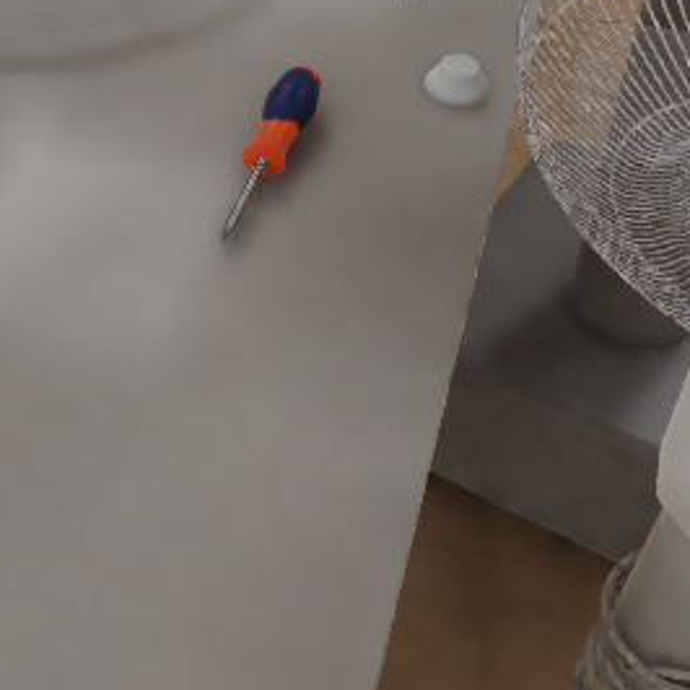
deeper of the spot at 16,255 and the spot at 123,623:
The spot at 16,255
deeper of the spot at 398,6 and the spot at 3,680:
The spot at 398,6
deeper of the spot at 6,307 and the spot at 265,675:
The spot at 6,307
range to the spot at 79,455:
27.2 inches
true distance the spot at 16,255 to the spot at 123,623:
10.8 inches
